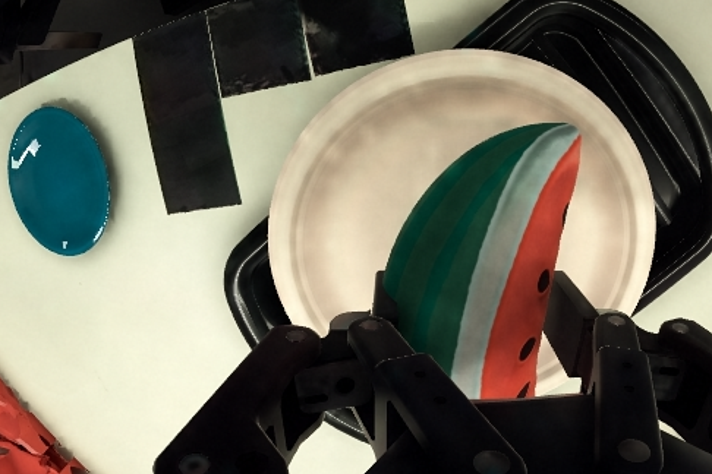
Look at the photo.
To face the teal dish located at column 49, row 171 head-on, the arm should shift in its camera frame up.
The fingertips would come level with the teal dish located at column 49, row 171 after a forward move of 11 cm.
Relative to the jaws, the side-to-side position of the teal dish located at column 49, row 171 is 25 cm to the left.
